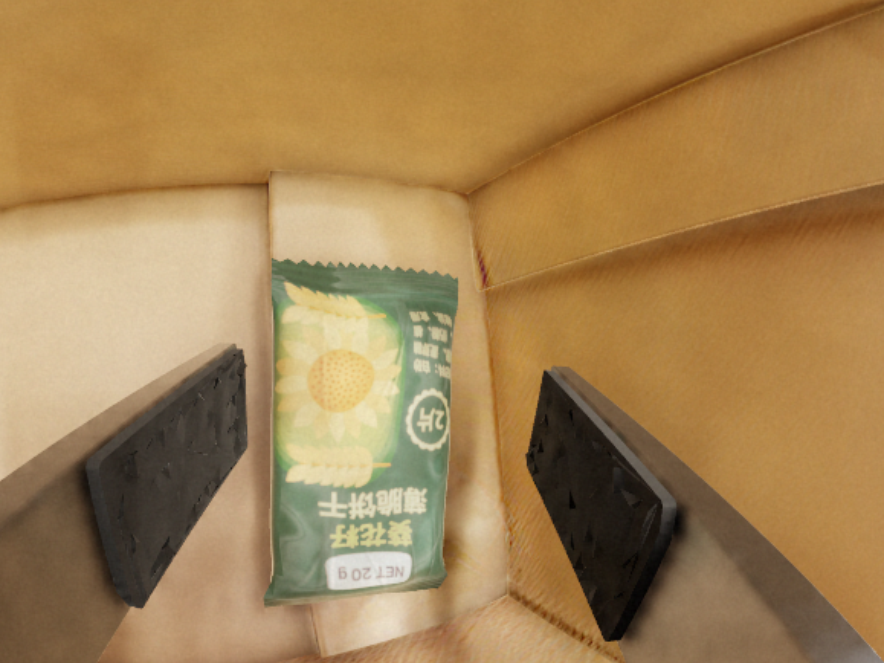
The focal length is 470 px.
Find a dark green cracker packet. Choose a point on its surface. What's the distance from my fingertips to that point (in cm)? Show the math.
Where the fingertips would meet: pixel (389, 409), depth ≈ 9.5 cm
Dark green cracker packet: pixel (351, 379), depth ≈ 11.1 cm
Forward = object depth - fingertip depth = 11.1 - 9.5 = 1.6 cm
Right of the fingertips ≈ -1.0 cm
Down from the fingertips ≈ -0.7 cm
Straight-line distance = √(forward² + right² + down²) = √(1.6² + (-1.0)² + (-0.7)²) = 2.0 cm
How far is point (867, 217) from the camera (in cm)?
4.6
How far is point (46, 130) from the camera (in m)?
0.062
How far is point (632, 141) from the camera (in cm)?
8.3
